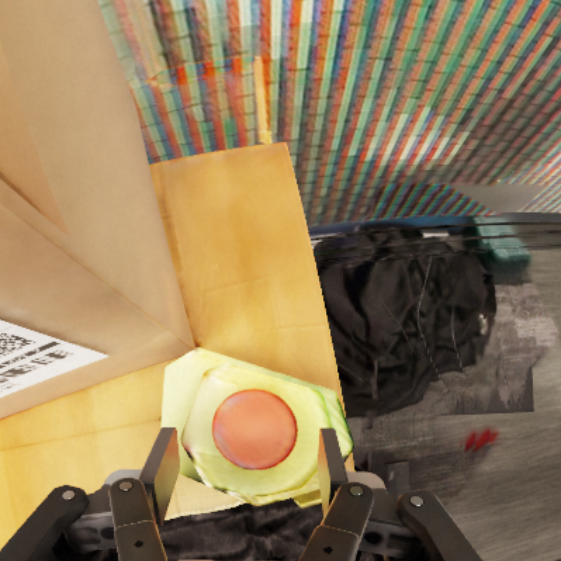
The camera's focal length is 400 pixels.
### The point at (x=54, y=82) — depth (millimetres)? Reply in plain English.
About 113 mm.

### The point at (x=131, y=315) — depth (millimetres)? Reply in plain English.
About 166 mm.

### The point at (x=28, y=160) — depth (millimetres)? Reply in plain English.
About 84 mm.

